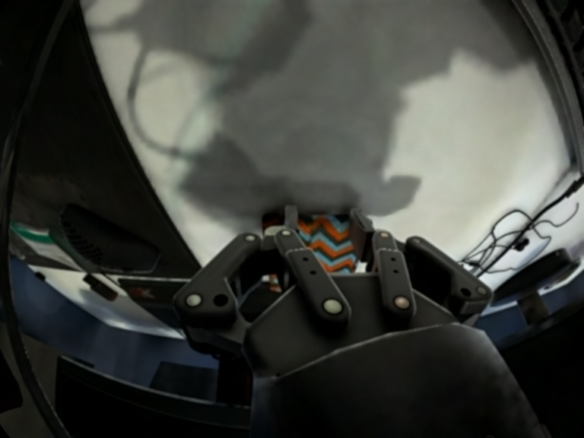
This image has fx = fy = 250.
Along the camera's viewing axis, the black earphones at pixel column 518, row 249 is 8 inches out.
Point column 41, row 309 sits deeper in the scene than point column 522, row 134, by 8 inches.
Point column 136, row 338 appears at a camera distance of 21 inches.
Measured from the camera, point column 233, row 188 is 6 inches away.
From the camera's viewpoint, the farther of point column 220, row 111 and point column 384, row 11 is point column 220, row 111.
The direct distance between point column 220, row 111 and the black earphones at pixel column 518, row 249 works out to 14 inches.
distance from point column 41, row 309 to point column 136, row 338 is roughly 12 inches
Point column 547, row 170 is at a depth of 5 inches.
